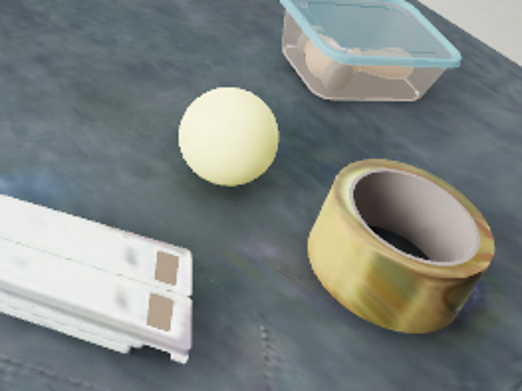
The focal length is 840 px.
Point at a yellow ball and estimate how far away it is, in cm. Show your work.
Location: (213, 145)
Endpoints: (178, 136), (277, 136)
Span in pixels = 277 - 178 = 99 px
Actual span ≈ 7.1 cm
Depth = focal length · actual span / span in pixels = 840 · 7.1 / 99 = 60.2 cm
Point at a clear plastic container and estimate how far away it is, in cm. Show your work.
Location: (304, 52)
Endpoints: (281, 46), (422, 96)
Span in pixels = √((422 - 281)² + (96 - 46)²) = 150 px
Actual span ≈ 14.7 cm
Depth = focal length · actual span / span in pixels = 840 · 14.7 / 150 = 82.3 cm
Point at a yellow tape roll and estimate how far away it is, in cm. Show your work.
Location: (417, 292)
Endpoints: (321, 208), (476, 285)
Span in pixels = √((476 - 321)² + (285 - 208)²) = 173 px
Actual span ≈ 11.3 cm
Depth = focal length · actual span / span in pixels = 840 · 11.3 / 173 = 54.9 cm
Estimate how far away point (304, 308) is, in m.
0.552
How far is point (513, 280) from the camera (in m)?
0.646
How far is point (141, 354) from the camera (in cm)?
48.2
